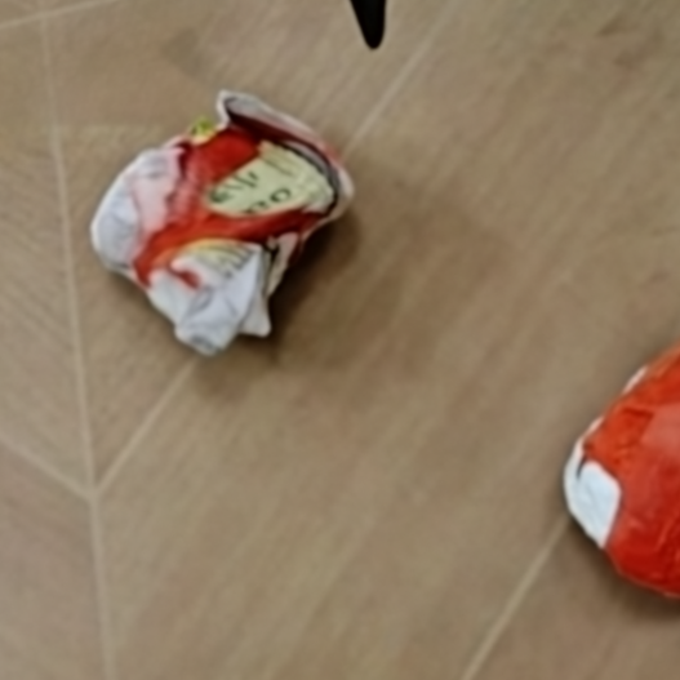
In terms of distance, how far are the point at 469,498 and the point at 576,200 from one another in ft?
0.374

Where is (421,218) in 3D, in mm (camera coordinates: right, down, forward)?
(30, -44, 479)

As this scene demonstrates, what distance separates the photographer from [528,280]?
0.463 meters

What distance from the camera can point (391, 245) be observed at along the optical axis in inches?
18.82

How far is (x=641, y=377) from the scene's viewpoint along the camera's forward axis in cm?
41.8

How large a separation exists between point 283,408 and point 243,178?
8.0cm

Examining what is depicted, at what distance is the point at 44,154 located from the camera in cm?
52.1

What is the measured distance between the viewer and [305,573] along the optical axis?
444 mm

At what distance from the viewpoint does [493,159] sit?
1.580ft

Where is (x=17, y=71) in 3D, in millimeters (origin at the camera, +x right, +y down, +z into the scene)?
(-126, -106, 536)

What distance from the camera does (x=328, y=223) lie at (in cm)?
48.6

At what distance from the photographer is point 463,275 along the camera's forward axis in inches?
18.44

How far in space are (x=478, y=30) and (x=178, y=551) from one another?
0.724ft

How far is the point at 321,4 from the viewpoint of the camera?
519 millimetres

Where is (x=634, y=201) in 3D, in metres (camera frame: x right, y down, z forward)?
(0.105, -0.049, 0.464)
